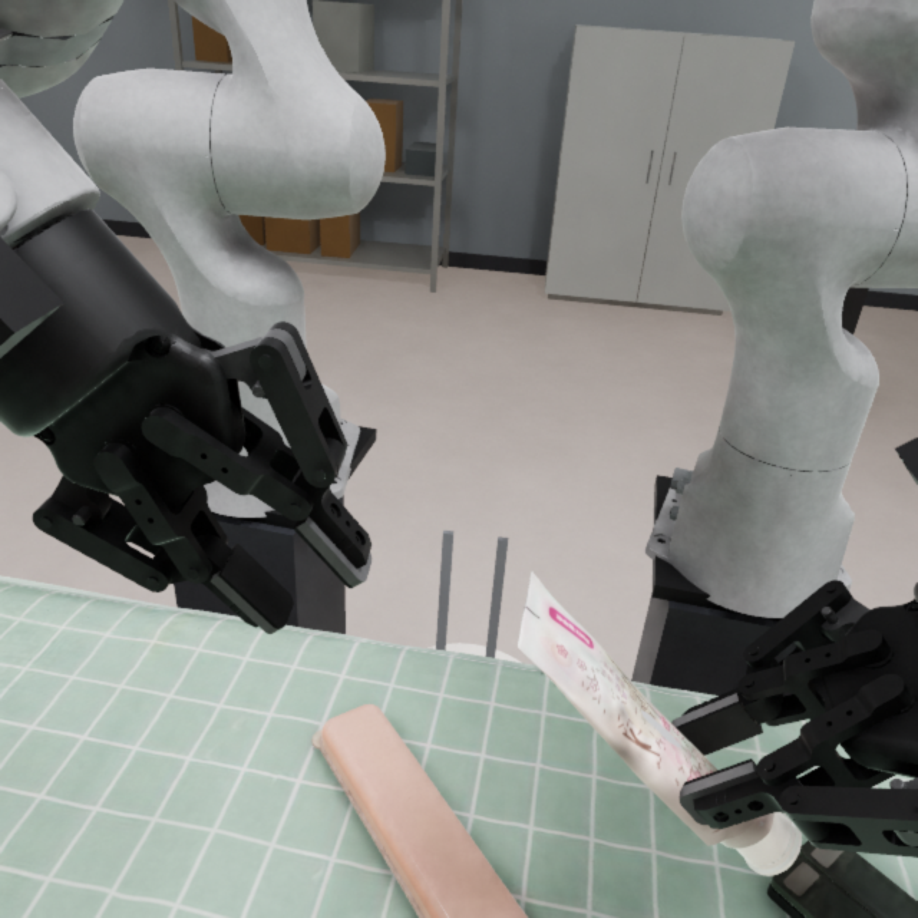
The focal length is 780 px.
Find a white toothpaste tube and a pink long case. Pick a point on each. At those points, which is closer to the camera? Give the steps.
White toothpaste tube: at (661, 773), depth ≈ 34.2 cm
Pink long case: at (418, 844), depth ≈ 46.1 cm
Depths: 34.2 < 46.1
Closer: white toothpaste tube
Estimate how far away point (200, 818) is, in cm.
49.3
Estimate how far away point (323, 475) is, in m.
0.293
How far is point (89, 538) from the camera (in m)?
0.317
